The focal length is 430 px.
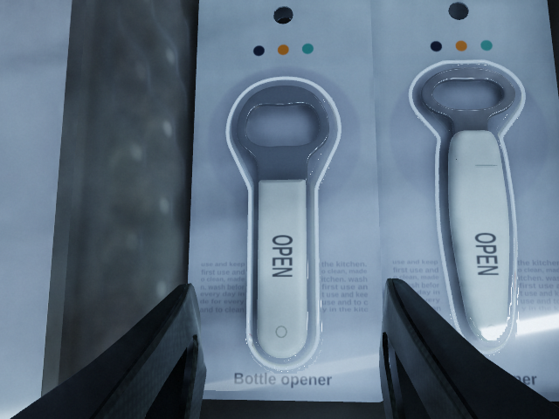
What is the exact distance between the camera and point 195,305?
105 mm

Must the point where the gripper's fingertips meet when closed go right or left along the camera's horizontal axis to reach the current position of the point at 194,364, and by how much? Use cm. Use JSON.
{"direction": "left", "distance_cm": 2.1}

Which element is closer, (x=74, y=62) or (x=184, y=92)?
(x=74, y=62)

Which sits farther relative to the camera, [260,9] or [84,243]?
[260,9]

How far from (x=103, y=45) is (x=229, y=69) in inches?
2.17

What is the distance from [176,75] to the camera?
175mm

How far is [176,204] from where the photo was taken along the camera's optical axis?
169 millimetres

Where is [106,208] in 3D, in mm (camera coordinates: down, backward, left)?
(0, -131, 52)

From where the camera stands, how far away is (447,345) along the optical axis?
7.2cm

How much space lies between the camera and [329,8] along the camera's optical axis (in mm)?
178

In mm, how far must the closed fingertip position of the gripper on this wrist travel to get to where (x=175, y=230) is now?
76

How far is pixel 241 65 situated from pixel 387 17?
0.06 meters

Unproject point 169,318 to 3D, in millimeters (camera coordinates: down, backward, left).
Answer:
(22, -86, 22)

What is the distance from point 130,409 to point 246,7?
0.16 m

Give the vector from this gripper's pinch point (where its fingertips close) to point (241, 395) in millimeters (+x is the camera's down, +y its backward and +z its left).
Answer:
(44, -50, 15)

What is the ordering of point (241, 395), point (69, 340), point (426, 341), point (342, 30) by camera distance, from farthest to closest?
point (342, 30), point (241, 395), point (69, 340), point (426, 341)

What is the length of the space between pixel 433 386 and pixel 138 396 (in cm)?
4.5

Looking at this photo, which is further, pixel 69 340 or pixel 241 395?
pixel 241 395

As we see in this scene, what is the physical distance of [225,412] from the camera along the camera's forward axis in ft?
0.53

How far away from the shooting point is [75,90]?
0.13m

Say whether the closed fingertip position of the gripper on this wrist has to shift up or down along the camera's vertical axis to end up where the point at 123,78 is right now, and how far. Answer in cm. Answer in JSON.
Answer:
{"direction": "up", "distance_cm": 6.6}

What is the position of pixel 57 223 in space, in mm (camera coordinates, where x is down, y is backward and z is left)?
(4, -119, 61)

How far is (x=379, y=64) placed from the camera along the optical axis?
174 mm

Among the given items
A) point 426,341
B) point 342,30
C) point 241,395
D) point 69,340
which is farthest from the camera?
point 342,30

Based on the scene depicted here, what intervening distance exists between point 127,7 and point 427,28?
0.12 metres

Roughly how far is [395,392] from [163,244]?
97 millimetres

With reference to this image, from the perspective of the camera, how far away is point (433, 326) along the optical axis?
78 mm
